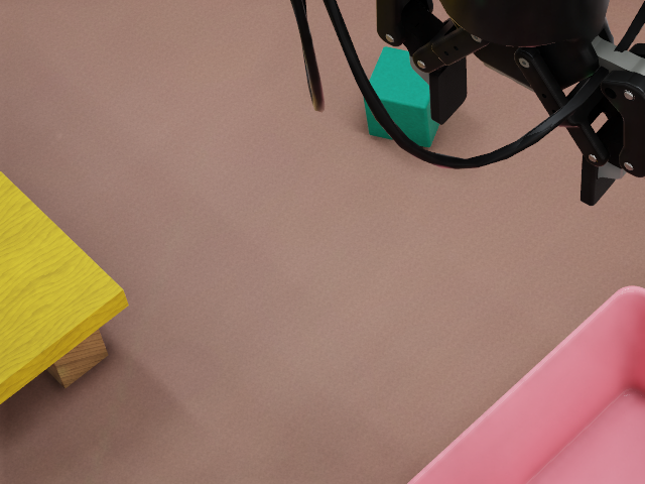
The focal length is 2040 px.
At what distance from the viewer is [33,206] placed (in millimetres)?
1445

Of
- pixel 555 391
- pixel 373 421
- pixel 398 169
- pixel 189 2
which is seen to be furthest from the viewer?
pixel 189 2

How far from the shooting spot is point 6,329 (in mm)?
1387

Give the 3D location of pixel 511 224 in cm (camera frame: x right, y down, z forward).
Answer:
(13.9, -1.3, 149.5)

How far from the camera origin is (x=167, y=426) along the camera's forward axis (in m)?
1.43

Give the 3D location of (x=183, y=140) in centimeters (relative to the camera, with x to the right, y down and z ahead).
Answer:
(-10.7, -7.8, 157.5)

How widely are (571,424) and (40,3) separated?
0.59 meters

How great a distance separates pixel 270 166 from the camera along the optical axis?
1.55 m

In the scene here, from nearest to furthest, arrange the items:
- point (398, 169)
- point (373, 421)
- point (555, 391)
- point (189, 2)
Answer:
point (555, 391), point (373, 421), point (398, 169), point (189, 2)

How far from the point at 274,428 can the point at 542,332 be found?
20.1 cm

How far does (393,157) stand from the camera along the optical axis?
1.54m

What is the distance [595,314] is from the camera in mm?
1309

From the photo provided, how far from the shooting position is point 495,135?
1.54 m

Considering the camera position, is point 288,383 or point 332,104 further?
point 332,104

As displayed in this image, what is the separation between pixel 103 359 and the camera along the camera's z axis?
1.47 m

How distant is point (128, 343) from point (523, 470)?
1.014 ft

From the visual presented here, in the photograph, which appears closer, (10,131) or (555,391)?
(555,391)

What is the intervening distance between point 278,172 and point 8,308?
0.26 meters

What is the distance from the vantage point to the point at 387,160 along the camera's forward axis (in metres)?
1.54

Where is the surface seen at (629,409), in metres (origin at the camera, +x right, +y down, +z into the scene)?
(0.210, 0.115, 1.390)

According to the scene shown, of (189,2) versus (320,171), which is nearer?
(320,171)

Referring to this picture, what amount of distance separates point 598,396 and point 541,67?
21.38 inches

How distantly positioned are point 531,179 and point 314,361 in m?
0.22
